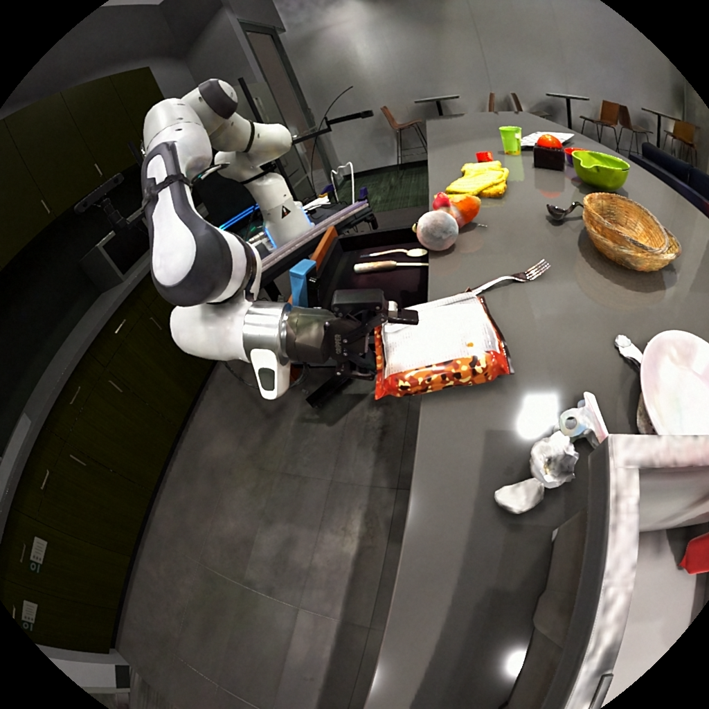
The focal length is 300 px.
Q: How far is the wicker basket at pixel (637, 235) from me, looking through this camera?
[a] 18 centimeters
[b] 39 centimeters
[c] 12 centimeters
[d] 26 centimeters
A: [b]
Q: Find the distance between the black box at pixel (545, 145) and the camera.
[a] 66 centimeters
[b] 110 centimeters
A: [a]
Q: How far back from the lens is the green bowl at pixel (615, 169)?
[a] 46 centimeters
[b] 90 centimeters
[c] 175 centimeters
[d] 24 centimeters
A: [a]
Q: Need the camera-distance difference: the yellow cloth at pixel (479, 180) minus the white crumpled paper at pixel (556, 450).
[a] 77 centimeters
[b] 124 centimeters
[c] 48 centimeters
[d] 198 centimeters
A: [c]
Q: Of the spot at (410, 431) and the spot at (654, 445), which one is farther from the camera?
[a] the spot at (410, 431)
[b] the spot at (654, 445)
A: [a]
